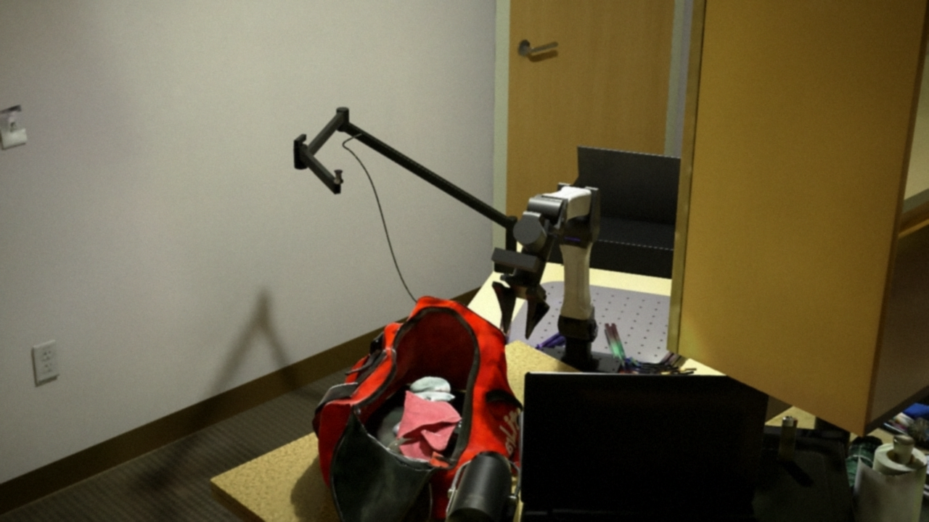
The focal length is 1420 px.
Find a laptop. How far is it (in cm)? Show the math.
Pixel: (707, 433)
Edges: (518, 437), (761, 442)
Span in the image = sqrt((761 - 518)^2 + (442 - 437)^2) = 243 px
True span: about 35.7 cm
Depth = focal length * true span / span in the image = 1420 * 35.7 / 243 = 208.6 cm
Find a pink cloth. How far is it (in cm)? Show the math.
Pixel: (435, 425)
Edges: (400, 421), (450, 436)
Span in the image = sqrt((450 - 400)^2 + (436 - 421)^2) = 52 px
True span: about 10.3 cm
Depth = focal length * true span / span in the image = 1420 * 10.3 / 52 = 281.3 cm
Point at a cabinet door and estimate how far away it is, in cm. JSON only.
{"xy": [696, 15], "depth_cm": 179.4}
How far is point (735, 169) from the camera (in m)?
1.819
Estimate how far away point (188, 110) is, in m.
4.101
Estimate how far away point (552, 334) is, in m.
3.496
